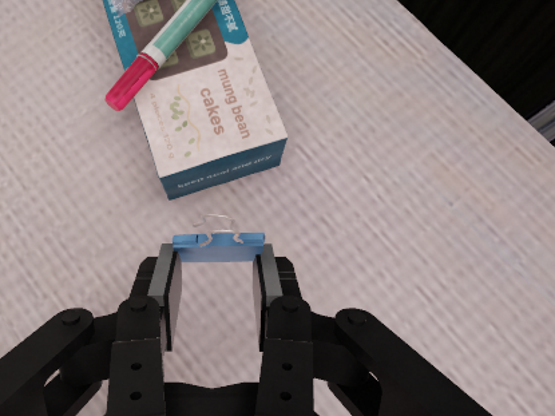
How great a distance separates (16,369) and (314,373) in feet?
0.266

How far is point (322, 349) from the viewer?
5.28 inches

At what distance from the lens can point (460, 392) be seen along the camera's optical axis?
113 millimetres

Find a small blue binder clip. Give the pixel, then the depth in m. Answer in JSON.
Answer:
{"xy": [222, 245], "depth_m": 0.160}

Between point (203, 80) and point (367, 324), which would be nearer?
point (367, 324)

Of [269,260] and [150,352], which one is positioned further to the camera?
[269,260]

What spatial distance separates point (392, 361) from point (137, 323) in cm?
6.8

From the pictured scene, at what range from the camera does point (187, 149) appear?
31.5cm

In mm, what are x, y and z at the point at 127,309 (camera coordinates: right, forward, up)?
(-44, 132, -30)

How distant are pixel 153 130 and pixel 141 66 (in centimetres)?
4.4

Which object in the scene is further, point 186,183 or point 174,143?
point 186,183

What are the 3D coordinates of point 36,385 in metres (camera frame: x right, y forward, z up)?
(-0.059, 0.108, -0.043)

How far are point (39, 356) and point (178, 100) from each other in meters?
0.241

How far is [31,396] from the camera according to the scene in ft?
0.350

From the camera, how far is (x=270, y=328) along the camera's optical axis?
0.129m

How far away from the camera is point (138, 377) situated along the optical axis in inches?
4.01

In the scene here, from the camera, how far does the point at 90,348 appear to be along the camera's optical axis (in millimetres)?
125

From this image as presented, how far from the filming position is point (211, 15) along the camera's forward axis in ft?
1.138
